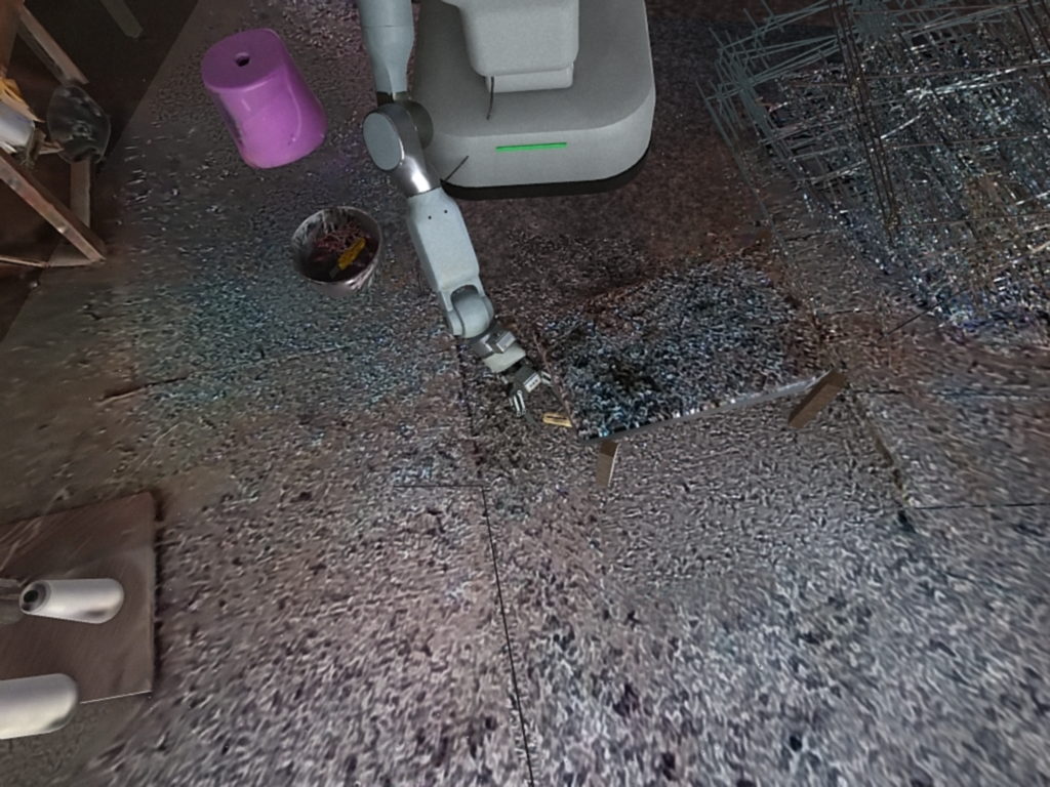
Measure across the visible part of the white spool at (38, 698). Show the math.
Real span ≈ 10.4 cm
Edge pixels: (35, 676), (43, 733)
Span in pixels = √((43 − 35)² + (733 − 676)²) = 58 px
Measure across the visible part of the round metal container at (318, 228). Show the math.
Real span ≈ 22.9 cm
Edge pixels: (290, 261), (383, 243)
Span in pixels = √((383 − 290)² + (261 − 243)²) = 95 px
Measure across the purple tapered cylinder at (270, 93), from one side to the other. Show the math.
Real span ≈ 24.4 cm
Edge pixels: (222, 119), (304, 76)
Span in pixels = √((304 − 222)² + (119 − 76)²) = 93 px
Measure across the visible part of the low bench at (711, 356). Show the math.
Real span ≈ 47.9 cm
Edge pixels: (563, 406), (811, 324)
Span in pixels = √((811 − 563)² + (406 − 324)²) = 261 px
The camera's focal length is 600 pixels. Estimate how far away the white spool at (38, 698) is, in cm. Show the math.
Depth = focal length × real span ÷ span in pixels = 600 × 10.4 ÷ 58 = 107.6 cm
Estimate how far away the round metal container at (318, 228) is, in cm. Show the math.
Depth = focal length × real span ÷ span in pixels = 600 × 22.9 ÷ 95 = 144.6 cm
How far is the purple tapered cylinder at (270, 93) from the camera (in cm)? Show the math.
Depth = focal length × real span ÷ span in pixels = 600 × 24.4 ÷ 93 = 157.4 cm
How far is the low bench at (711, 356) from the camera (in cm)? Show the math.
Depth = focal length × real span ÷ span in pixels = 600 × 47.9 ÷ 261 = 110.1 cm
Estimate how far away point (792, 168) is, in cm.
153.3
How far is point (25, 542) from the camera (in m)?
1.29
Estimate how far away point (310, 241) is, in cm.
150.4
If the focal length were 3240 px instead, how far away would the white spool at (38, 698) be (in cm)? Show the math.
Depth = focal length × real span ÷ span in pixels = 3240 × 10.4 ÷ 58 = 581.0 cm
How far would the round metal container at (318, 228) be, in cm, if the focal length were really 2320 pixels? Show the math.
Depth = focal length × real span ÷ span in pixels = 2320 × 22.9 ÷ 95 = 559.2 cm
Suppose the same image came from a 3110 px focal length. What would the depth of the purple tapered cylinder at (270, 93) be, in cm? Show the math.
Depth = focal length × real span ÷ span in pixels = 3110 × 24.4 ÷ 93 = 816.0 cm
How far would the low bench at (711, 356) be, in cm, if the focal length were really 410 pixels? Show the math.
Depth = focal length × real span ÷ span in pixels = 410 × 47.9 ÷ 261 = 75.2 cm
